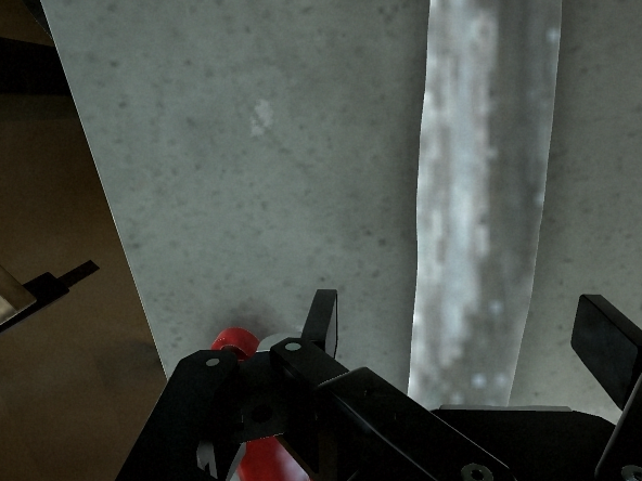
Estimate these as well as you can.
If you compare the surface at x=259, y=447 and the surface at x=242, y=338, the one nearest the gripper jaws is the surface at x=242, y=338.
To be aimed dead at the surface at x=420, y=241, I should move in my camera view up.
Measured left/right from the fingertips, the surface at x=420, y=241 sits 0.4 inches to the left.
The distance from the camera to the surface at x=420, y=241 comes out to 6.9 inches.
